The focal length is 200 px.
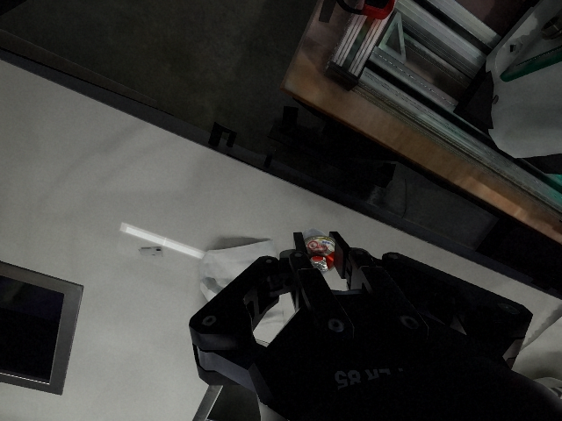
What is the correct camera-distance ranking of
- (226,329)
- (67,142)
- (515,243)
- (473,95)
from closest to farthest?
1. (226,329)
2. (67,142)
3. (473,95)
4. (515,243)

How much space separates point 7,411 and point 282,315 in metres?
0.41

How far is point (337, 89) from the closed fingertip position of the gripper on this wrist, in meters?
0.22

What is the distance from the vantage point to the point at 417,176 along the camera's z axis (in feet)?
3.54

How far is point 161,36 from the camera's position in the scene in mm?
869

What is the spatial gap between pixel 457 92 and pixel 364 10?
179mm

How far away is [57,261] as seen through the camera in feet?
0.71

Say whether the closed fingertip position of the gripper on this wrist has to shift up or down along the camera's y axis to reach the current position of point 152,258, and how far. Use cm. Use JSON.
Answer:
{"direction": "down", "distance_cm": 2.5}

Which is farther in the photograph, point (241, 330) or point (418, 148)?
point (418, 148)

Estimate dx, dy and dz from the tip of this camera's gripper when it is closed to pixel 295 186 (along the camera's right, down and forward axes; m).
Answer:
(-0.014, -0.053, 0.034)

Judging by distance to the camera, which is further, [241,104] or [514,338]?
[241,104]

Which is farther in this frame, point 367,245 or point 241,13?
point 241,13

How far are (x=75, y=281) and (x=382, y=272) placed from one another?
31.5 cm

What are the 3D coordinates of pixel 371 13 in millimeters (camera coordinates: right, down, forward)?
(95, -207, 209)

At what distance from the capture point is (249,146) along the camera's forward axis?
1008 millimetres

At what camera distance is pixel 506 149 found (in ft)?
0.82

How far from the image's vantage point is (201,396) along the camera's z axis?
0.28 meters

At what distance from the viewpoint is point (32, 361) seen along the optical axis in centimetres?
27.6

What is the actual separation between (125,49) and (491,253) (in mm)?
2144

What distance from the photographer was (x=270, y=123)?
98.1 centimetres

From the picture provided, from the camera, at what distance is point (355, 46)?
23.2 centimetres

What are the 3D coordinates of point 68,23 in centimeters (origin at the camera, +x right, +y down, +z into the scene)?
(-90.8, -79.9, 84.5)

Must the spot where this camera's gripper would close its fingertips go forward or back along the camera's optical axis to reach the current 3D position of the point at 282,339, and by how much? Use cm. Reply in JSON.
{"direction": "back", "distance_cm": 10.0}

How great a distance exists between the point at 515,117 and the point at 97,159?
17.38 inches

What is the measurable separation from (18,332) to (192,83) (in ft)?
3.27

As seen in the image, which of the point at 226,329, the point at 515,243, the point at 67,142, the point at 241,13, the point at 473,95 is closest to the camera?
the point at 226,329

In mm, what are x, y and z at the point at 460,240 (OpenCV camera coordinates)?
(1085, 183, 1197)
